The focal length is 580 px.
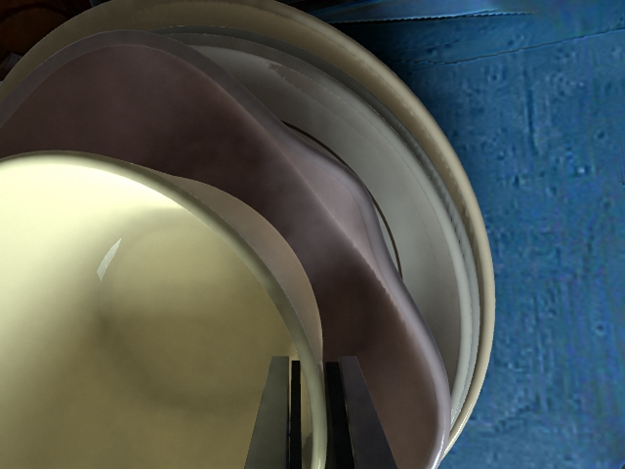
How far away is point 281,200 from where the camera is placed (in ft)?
0.68

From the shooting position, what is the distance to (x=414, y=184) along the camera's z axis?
0.571 feet

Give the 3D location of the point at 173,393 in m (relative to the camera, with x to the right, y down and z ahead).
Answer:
(-0.048, 0.055, 0.197)

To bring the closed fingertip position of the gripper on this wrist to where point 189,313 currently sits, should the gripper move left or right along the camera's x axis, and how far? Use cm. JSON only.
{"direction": "left", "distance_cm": 4.1}

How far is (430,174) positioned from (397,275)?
4.3cm

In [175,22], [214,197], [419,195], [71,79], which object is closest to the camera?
[214,197]

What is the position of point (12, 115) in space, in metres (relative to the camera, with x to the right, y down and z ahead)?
(-0.084, -0.033, 0.158)

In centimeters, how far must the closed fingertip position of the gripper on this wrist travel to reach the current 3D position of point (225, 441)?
5.9

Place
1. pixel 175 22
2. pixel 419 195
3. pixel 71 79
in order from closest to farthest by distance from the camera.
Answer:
pixel 71 79 → pixel 419 195 → pixel 175 22

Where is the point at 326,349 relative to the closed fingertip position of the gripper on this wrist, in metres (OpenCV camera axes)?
(0.005, 0.003, 0.081)

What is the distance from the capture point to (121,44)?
0.470 ft

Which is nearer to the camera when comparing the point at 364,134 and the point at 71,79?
the point at 71,79

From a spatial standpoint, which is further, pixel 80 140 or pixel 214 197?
pixel 80 140

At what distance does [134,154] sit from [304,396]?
0.11 meters

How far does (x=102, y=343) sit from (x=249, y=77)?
103 millimetres

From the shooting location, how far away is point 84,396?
187 millimetres

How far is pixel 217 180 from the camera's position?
21.2 cm

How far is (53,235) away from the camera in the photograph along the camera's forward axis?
0.548 ft

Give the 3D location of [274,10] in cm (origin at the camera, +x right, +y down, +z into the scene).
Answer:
(-1.1, -6.7, 17.3)

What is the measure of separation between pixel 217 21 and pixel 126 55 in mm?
53

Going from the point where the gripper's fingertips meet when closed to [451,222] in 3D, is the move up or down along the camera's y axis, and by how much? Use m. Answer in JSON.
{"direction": "up", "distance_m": 0.043}

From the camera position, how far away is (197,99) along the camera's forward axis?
18.1cm

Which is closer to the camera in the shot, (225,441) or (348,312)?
(225,441)

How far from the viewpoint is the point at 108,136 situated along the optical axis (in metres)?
0.19

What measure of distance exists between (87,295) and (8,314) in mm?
26

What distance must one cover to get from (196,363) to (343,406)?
9.3cm

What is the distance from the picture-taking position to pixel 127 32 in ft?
0.46
